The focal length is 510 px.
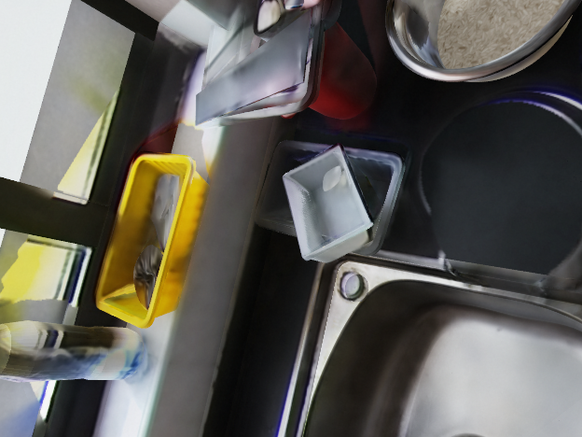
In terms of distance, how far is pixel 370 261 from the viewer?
26.79 inches

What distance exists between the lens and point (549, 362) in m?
0.677

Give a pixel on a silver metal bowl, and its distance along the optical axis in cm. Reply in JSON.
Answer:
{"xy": [416, 11], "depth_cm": 66.0}

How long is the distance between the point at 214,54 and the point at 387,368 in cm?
50.9

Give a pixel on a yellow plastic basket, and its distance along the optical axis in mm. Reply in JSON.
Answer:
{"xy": [177, 260], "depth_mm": 649}

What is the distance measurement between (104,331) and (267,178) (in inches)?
11.89

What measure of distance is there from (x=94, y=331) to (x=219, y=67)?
14.90 inches

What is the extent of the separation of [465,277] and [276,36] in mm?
356

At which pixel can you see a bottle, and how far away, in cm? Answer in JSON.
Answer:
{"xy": [69, 357], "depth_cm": 60.3}

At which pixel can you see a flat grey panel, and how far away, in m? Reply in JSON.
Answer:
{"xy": [268, 72], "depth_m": 0.594}

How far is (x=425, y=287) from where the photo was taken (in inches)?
26.18

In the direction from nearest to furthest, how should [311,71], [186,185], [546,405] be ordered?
[311,71]
[186,185]
[546,405]

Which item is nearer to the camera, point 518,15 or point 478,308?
point 518,15

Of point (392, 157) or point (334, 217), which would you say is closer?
point (392, 157)

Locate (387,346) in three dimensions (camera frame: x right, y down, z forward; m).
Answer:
(0.140, 0.186, 0.748)

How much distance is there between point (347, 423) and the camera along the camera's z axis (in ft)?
2.413

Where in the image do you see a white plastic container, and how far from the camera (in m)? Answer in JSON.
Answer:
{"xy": [324, 215], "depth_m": 0.688}

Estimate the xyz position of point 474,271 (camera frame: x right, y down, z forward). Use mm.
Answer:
(209, 60, 587)

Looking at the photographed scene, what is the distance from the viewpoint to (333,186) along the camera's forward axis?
26.48 inches

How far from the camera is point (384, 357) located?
752 mm

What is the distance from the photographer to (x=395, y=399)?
782 millimetres

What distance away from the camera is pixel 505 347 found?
71.4 cm
